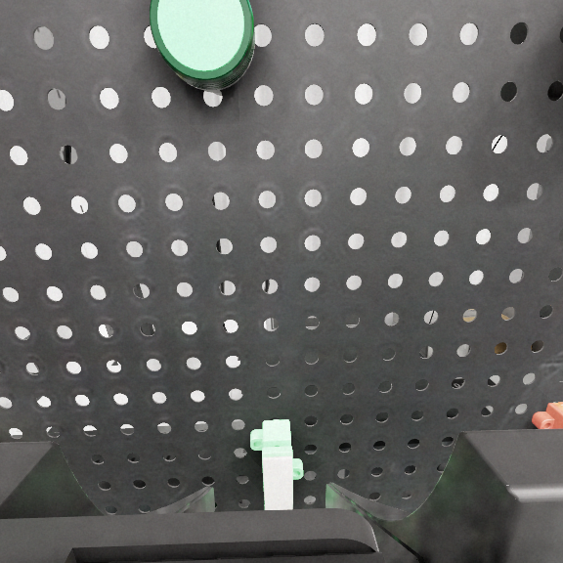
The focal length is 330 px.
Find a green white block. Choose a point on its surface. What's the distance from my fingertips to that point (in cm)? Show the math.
Where the fingertips would meet: at (270, 493), depth: about 13.9 cm
Green white block: at (283, 498), depth: about 13.8 cm
Ahead = object depth - fingertip depth = 13.8 - 13.9 = -0.1 cm
Right of the fingertips: about 0.6 cm
Down from the fingertips: about 0.1 cm
Total distance = sqrt(ahead^2 + right^2 + down^2) = sqrt((-0.1)^2 + 0.6^2 + 0.1^2) = 0.6 cm
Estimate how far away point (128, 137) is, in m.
0.108
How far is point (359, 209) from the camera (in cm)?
11.9
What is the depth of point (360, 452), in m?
0.155
